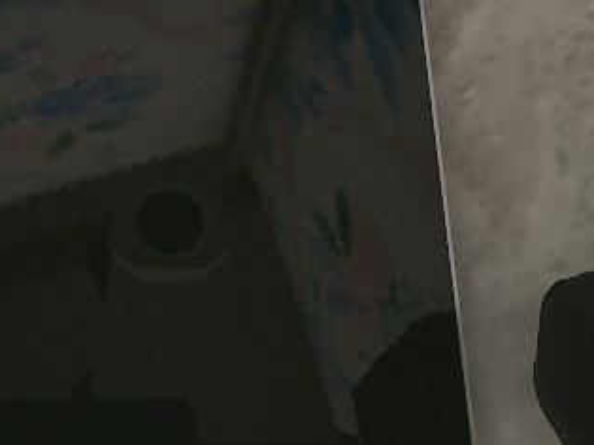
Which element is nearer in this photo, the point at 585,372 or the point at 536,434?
the point at 585,372

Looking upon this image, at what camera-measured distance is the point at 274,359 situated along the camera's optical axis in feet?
0.333

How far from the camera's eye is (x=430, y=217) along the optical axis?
110 millimetres

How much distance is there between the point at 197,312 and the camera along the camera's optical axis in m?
0.101

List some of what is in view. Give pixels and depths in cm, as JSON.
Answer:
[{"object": "black phone", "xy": [257, 406], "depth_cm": 10.0}]

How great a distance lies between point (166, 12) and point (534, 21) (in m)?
0.065

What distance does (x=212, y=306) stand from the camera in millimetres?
101

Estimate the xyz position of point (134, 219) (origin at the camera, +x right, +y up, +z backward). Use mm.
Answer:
(-23, 0, -102)

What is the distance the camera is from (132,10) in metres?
0.109

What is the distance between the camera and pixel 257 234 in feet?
0.344

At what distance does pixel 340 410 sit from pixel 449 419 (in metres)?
0.014

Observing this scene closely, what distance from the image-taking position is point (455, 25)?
0.131m

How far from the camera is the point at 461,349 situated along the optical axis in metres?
0.107

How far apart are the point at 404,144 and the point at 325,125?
0.012 metres

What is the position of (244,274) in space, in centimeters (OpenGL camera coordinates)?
(-0.8, -0.7, -10.3)

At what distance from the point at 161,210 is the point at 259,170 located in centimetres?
1.6

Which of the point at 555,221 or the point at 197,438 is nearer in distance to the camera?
the point at 197,438

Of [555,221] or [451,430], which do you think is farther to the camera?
[555,221]
